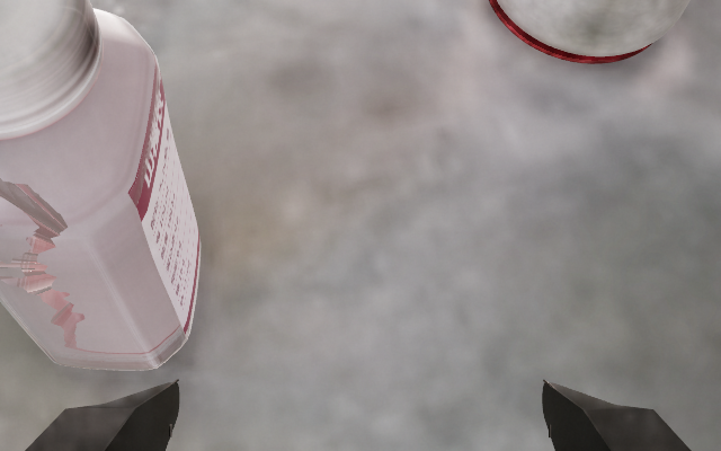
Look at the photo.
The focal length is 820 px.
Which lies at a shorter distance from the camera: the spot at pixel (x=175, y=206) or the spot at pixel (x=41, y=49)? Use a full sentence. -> Comparing the spot at pixel (x=175, y=206) with the spot at pixel (x=41, y=49), the nearer to the camera is the spot at pixel (x=41, y=49).
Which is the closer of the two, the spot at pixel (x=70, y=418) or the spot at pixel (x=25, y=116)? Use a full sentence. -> Weighing the spot at pixel (x=70, y=418) against the spot at pixel (x=25, y=116) for camera distance, the nearer is the spot at pixel (x=70, y=418).
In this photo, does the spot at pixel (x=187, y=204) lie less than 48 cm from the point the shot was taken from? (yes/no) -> yes
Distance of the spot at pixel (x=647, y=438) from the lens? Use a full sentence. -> The spot at pixel (x=647, y=438) appears at a camera distance of 12.9 cm.
